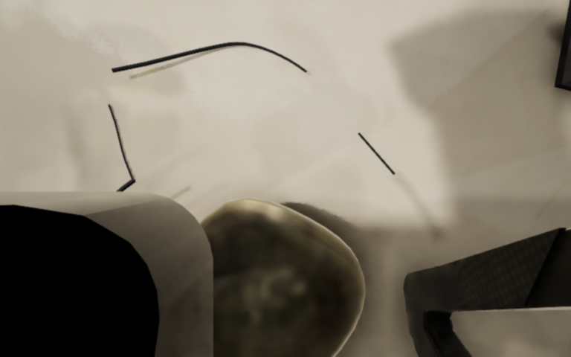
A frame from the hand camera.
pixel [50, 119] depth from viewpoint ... 12.9 cm.
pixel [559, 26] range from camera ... 13.5 cm.
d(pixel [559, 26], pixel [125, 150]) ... 17.2 cm.
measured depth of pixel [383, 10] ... 13.5 cm.
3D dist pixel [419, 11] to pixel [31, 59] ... 15.0 cm.
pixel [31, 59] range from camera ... 13.2 cm.
